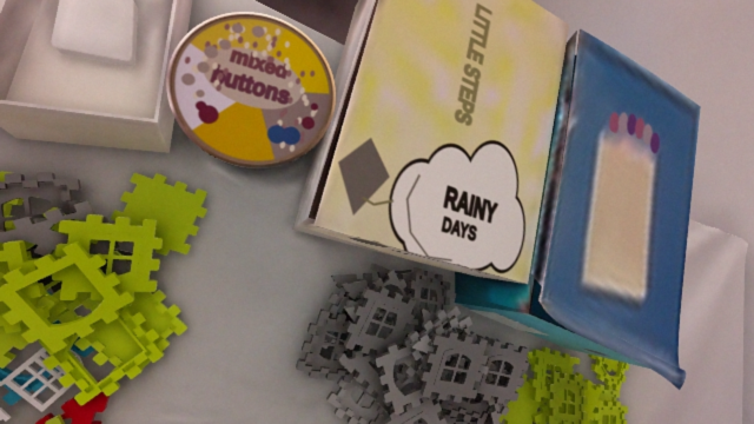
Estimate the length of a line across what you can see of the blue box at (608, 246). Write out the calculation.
Physical size ≈ 27.1 cm
Endpoints: (560, 346), (683, 94)
Size in the image = sqrt((683 - 560)^2 + (346 - 94)^2) = 280 px
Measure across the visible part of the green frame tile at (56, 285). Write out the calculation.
Physical size ≈ 5.3 cm
Endpoints: (41, 258), (84, 335)
Size in the image = sqrt((84 - 41)^2 + (335 - 258)^2) = 88 px
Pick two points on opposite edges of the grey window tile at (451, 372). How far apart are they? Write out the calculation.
Physical size ≈ 5.3 cm
Endpoints: (443, 400), (463, 334)
Size in the image = sqrt((463 - 443)^2 + (400 - 334)^2) = 69 px
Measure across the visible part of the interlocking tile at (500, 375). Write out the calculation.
Physical size ≈ 4.9 cm
Endpoints: (494, 396), (511, 343)
Size in the image = sqrt((511 - 494)^2 + (396 - 343)^2) = 56 px
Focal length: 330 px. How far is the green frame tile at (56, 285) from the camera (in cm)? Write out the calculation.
Depth = focal length * physical size / size in the image = 330 * 5.3 / 88 = 19.9 cm
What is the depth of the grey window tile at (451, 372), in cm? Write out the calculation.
Depth = focal length * physical size / size in the image = 330 * 5.3 / 69 = 25.3 cm
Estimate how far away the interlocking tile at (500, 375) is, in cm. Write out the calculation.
Depth = focal length * physical size / size in the image = 330 * 4.9 / 56 = 28.9 cm
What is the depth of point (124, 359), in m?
0.222
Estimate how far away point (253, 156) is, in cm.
22.5
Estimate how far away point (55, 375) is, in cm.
20.7
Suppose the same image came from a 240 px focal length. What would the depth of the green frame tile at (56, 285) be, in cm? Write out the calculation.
Depth = focal length * physical size / size in the image = 240 * 5.3 / 88 = 14.5 cm
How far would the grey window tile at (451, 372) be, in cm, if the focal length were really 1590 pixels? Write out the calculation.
Depth = focal length * physical size / size in the image = 1590 * 5.3 / 69 = 122.1 cm
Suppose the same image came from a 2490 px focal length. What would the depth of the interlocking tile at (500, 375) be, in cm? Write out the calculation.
Depth = focal length * physical size / size in the image = 2490 * 4.9 / 56 = 217.9 cm
